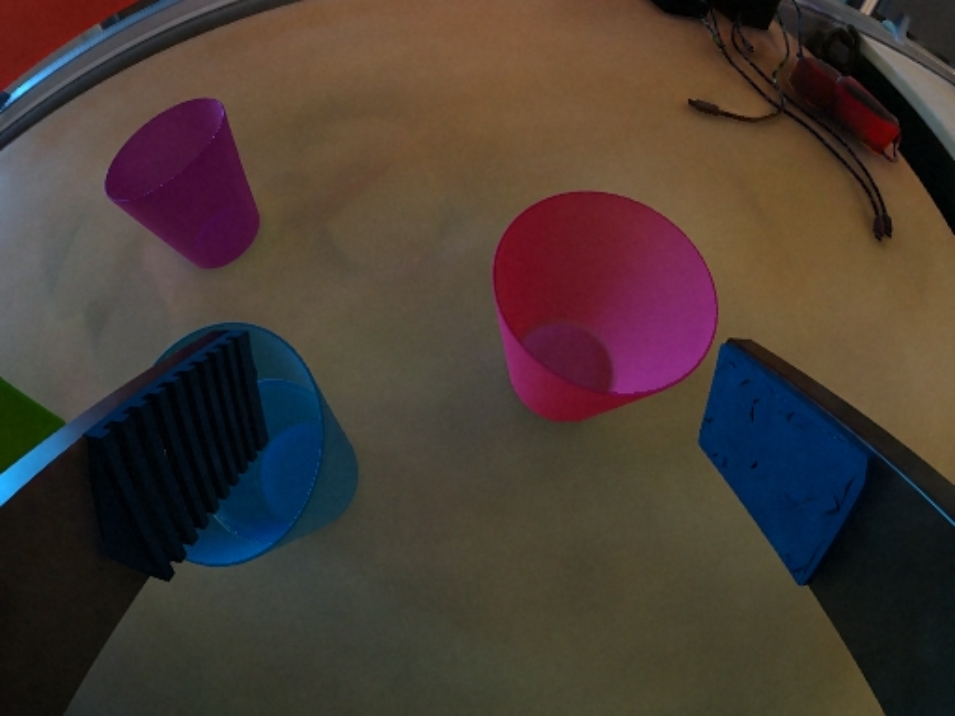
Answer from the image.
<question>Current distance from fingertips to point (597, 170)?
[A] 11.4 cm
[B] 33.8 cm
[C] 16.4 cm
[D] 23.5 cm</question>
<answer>D</answer>
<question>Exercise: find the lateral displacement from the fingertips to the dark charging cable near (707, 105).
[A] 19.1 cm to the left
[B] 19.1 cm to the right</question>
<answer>B</answer>
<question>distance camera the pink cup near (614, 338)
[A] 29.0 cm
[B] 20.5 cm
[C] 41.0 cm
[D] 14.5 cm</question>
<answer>B</answer>
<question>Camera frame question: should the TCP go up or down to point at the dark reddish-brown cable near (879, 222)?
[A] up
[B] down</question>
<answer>A</answer>
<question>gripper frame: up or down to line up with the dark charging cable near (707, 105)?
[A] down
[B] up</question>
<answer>B</answer>
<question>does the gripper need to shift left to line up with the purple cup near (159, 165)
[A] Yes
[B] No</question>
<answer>A</answer>
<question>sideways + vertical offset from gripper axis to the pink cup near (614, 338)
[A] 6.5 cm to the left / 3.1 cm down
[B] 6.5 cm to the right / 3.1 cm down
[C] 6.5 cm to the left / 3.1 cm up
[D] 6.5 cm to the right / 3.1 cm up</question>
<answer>B</answer>
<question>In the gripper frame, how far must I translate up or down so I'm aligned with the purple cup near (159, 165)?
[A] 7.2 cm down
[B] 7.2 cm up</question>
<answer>B</answer>
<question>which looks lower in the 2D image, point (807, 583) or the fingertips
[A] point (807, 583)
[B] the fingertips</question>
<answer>A</answer>
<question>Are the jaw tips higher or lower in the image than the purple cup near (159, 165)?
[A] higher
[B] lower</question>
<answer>B</answer>
